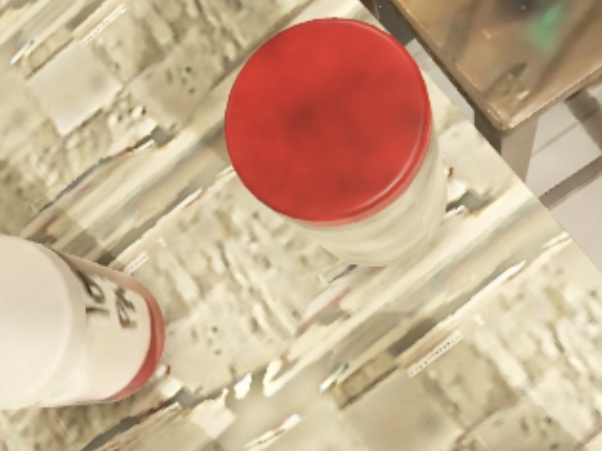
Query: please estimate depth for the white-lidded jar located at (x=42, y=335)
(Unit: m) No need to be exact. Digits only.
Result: 0.44
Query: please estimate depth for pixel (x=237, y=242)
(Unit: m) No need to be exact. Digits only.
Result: 0.57
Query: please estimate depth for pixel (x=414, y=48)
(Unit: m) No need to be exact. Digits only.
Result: 1.41
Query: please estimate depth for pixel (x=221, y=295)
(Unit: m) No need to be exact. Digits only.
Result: 0.57
